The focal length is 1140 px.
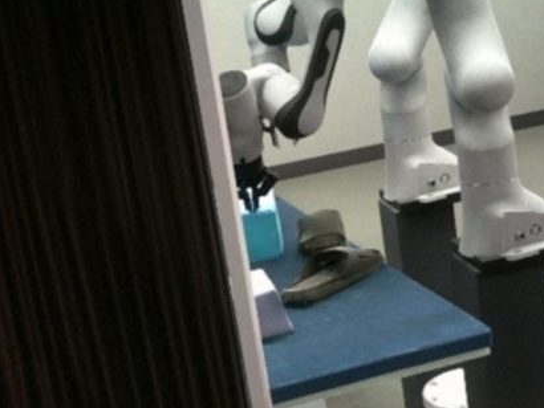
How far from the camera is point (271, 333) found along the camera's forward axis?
1937 millimetres

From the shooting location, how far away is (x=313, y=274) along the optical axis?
219.6 cm

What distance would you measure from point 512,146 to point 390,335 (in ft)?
1.561

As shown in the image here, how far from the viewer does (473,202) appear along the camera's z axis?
212.6cm

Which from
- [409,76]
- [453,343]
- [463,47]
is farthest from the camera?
[409,76]

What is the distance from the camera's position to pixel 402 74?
97.61 inches

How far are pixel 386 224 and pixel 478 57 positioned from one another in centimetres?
76.2

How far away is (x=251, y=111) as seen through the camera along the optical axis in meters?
2.145

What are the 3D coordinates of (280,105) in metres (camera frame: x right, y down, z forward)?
(0.016, -0.185, 2.128)

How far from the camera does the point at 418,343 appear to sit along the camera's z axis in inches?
71.64

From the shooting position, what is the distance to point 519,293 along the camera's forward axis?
2.142 metres

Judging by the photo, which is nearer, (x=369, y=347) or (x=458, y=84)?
(x=369, y=347)

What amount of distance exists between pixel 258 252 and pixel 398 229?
40.2 cm

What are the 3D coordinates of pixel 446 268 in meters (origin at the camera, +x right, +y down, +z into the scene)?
(0.408, 0.150, 2.648)

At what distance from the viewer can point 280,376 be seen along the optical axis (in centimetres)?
177.5

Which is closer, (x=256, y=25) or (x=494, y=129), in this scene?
(x=494, y=129)

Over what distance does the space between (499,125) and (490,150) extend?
0.207 feet

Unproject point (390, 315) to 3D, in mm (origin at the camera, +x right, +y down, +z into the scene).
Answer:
(205, 193, 1958)

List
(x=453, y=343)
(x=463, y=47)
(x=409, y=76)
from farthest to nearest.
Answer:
(x=409, y=76) > (x=463, y=47) > (x=453, y=343)

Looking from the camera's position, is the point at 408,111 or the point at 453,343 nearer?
the point at 453,343

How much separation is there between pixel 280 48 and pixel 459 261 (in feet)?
2.483

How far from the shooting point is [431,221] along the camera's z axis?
2.615m

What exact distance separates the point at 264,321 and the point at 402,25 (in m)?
0.868
